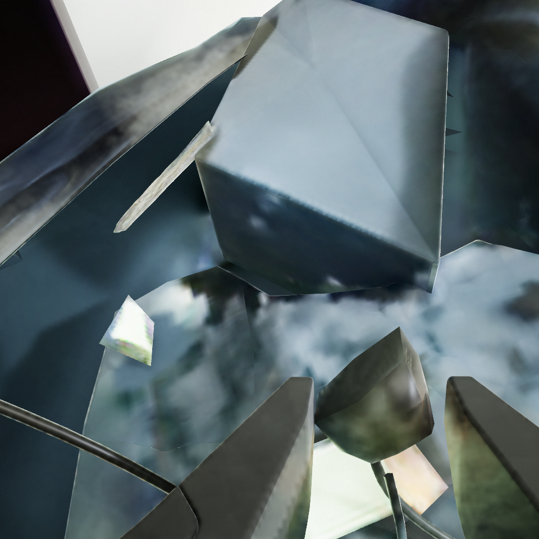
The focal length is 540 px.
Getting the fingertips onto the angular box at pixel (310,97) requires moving 1.6 centimetres to the left, 4.5 centimetres up and 9.8 centimetres forward.
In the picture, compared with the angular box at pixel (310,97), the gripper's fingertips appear lower.
